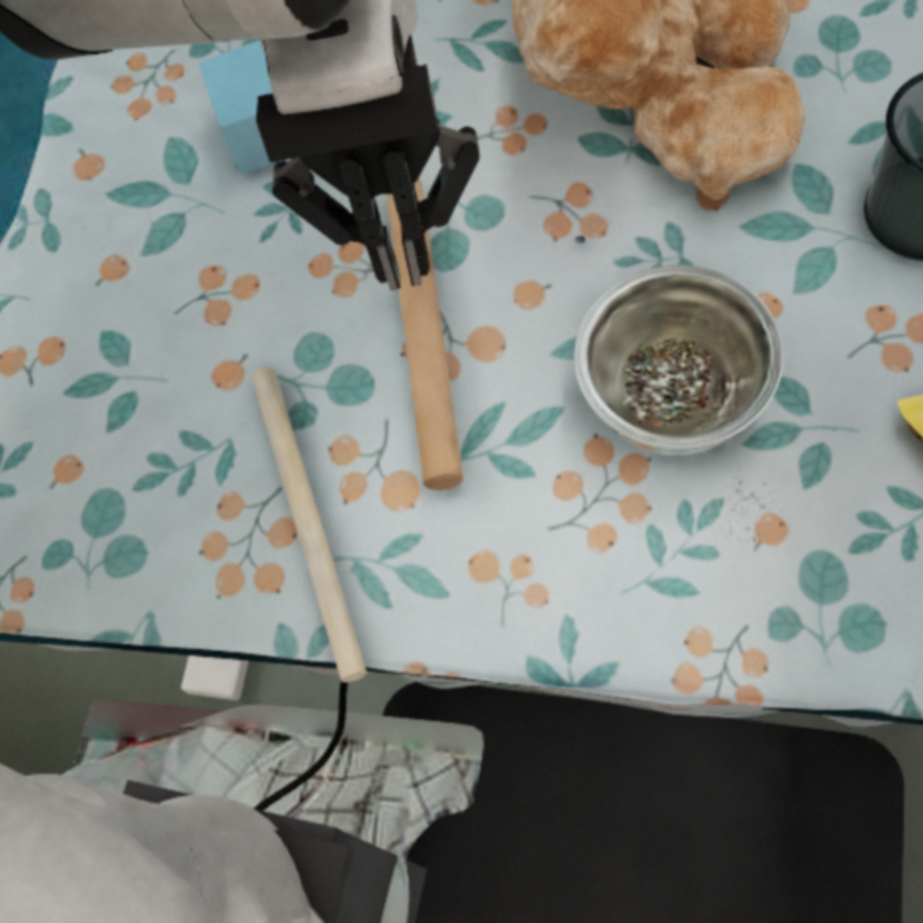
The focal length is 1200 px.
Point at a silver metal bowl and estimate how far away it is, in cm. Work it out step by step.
Location: (701, 311)
Edge pixels: (608, 426), (748, 286)
Size in pixels = sqrt((748 - 608)^2 + (426 - 286)^2) = 198 px
True size: about 13.4 cm
Distance = focal length * true size / size in pixels = 1200 * 13.4 / 198 = 81.2 cm
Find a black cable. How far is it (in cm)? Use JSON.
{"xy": [306, 774], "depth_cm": 86.2}
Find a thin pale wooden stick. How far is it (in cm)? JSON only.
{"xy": [311, 539], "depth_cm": 79.4}
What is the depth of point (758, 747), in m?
1.276
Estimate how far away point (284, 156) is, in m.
0.627
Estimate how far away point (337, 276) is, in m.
0.893
